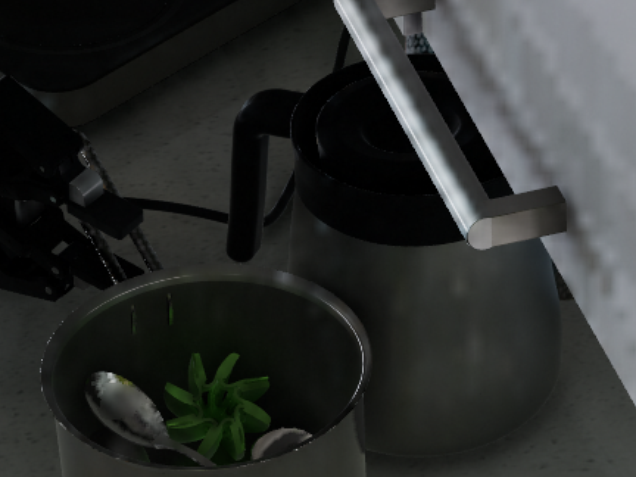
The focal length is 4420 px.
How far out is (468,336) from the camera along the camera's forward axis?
2.339 m

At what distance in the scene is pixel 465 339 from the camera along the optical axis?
2.340 meters

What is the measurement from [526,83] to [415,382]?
2.225 feet

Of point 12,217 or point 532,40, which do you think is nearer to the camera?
point 532,40

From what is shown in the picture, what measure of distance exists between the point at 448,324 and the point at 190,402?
144 millimetres

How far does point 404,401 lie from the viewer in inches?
92.68

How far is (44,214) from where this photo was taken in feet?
7.938

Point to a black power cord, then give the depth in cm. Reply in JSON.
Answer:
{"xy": [147, 203], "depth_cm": 252.5}

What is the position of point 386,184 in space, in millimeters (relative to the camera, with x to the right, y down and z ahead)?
(36, -28, 2307)

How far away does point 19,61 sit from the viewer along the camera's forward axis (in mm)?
2643

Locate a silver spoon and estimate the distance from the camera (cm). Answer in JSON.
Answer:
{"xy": [136, 412], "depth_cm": 235.7}

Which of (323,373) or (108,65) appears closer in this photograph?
(323,373)

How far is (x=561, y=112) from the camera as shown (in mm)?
1642

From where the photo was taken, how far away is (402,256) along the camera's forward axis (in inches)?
90.99

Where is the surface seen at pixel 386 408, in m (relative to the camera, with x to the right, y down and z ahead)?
(0.037, 0.091, 2.359)

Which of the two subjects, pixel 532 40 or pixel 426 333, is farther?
pixel 426 333

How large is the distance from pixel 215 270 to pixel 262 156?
7.9 cm

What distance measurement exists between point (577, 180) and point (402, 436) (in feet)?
2.428

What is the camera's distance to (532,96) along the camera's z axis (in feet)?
5.510
